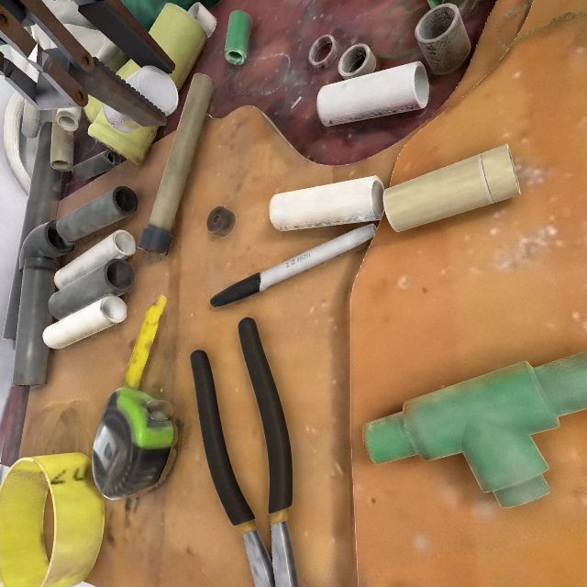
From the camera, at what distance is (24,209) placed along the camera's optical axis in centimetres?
57.1

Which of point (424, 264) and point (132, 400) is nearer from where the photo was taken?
point (424, 264)

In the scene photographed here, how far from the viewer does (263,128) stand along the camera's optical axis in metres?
0.329

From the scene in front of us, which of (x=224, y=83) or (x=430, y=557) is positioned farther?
(x=224, y=83)

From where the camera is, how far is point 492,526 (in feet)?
0.574

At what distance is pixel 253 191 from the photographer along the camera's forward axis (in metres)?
0.320

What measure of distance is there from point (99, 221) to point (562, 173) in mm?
409

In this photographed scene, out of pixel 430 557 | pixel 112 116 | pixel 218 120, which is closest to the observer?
pixel 430 557

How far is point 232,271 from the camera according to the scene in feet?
1.033

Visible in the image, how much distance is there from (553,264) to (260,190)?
0.207 m

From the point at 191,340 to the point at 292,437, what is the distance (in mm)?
122

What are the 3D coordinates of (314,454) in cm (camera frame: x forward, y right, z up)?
(24.0, 1.2, -9.5)

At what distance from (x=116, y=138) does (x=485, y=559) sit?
16.81 inches

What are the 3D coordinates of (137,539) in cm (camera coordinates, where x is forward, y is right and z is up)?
(31.4, -12.1, -19.1)

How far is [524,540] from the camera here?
0.549 ft

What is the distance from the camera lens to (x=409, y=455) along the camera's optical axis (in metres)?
0.185

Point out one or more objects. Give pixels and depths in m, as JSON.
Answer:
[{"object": "black handled pliers", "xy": [268, 394], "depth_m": 0.255}, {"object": "green tee fitting", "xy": [494, 447], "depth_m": 0.157}, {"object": "white pipe", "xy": [404, 93], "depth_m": 0.241}]

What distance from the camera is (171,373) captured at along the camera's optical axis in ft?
1.089
